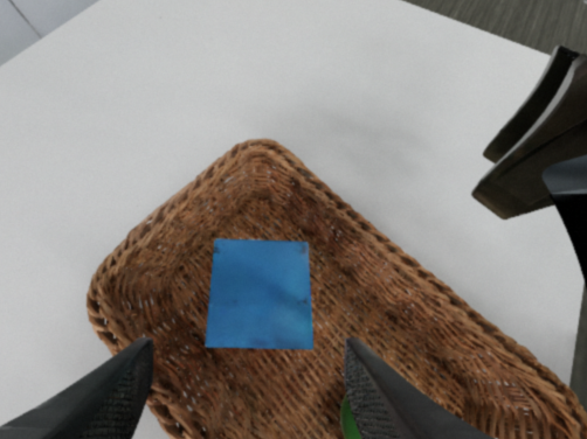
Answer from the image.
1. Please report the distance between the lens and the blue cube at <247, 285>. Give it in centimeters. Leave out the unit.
13.0
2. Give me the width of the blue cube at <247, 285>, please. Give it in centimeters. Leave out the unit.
5.0
